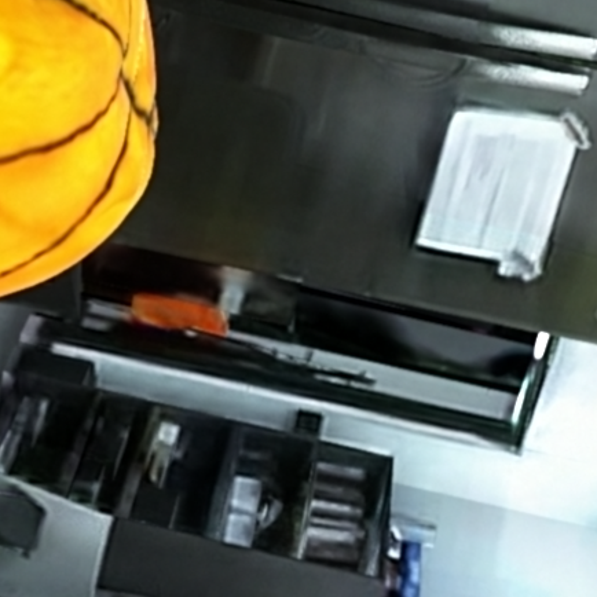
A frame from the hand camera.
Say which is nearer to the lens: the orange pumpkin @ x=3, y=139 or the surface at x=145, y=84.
orange pumpkin @ x=3, y=139
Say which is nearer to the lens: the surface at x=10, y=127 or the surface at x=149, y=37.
surface at x=10, y=127
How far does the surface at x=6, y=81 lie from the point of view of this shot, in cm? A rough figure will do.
34
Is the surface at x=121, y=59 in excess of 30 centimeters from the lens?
Yep
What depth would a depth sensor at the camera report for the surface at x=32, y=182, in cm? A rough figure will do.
35
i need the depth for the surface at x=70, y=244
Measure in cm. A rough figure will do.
38
